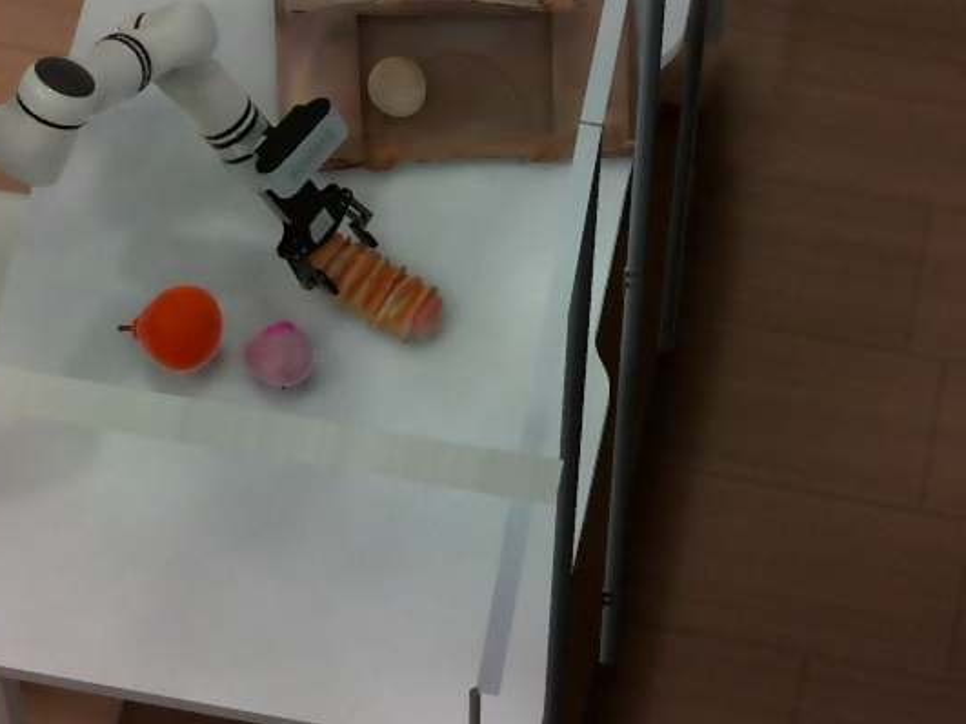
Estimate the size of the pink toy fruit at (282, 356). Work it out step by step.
True span ≈ 6.2 cm
Endpoints: (258, 332), (303, 378)
Span in pixels = √((303 − 258)² + (378 − 332)²) = 64 px
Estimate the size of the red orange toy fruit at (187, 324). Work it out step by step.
True span ≈ 8.2 cm
Endpoints: (149, 355), (216, 301)
Span in pixels = √((216 − 149)² + (355 − 301)²) = 86 px
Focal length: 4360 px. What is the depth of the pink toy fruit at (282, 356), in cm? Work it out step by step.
Distance from the camera = focal length × true span ÷ span in pixels = 4360 × 6.2 ÷ 64 = 422.4 cm
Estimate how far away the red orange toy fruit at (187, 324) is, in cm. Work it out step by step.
Distance from the camera = focal length × true span ÷ span in pixels = 4360 × 8.2 ÷ 86 = 415.7 cm
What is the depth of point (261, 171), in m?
4.04
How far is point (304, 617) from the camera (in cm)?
409.1
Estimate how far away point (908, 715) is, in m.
4.83
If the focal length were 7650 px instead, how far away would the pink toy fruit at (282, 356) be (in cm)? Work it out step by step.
Distance from the camera = focal length × true span ÷ span in pixels = 7650 × 6.2 ÷ 64 = 741.1 cm
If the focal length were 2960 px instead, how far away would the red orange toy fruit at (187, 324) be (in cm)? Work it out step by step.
Distance from the camera = focal length × true span ÷ span in pixels = 2960 × 8.2 ÷ 86 = 282.2 cm
